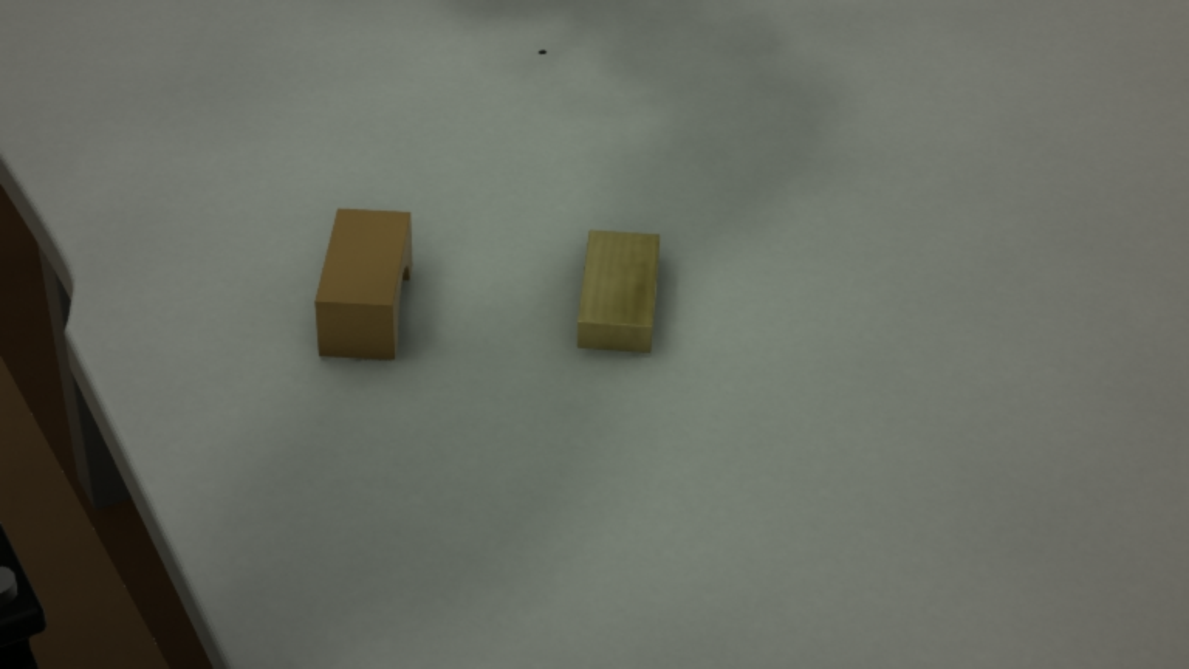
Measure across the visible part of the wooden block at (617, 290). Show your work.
Real size ~ 2.8 cm
Edge pixels: (582, 288), (656, 294)
Size in pixels = sqrt((656 - 582)**2 + (294 - 288)**2) = 74 px
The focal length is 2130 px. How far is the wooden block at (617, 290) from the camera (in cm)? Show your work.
Distance from the camera = focal length * real size / size in pixels = 2130 * 2.8 / 74 = 80.6 cm
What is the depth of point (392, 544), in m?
0.722
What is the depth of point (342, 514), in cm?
73.3
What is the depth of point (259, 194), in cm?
87.8
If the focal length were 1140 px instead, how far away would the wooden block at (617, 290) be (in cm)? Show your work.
Distance from the camera = focal length * real size / size in pixels = 1140 * 2.8 / 74 = 43.1 cm
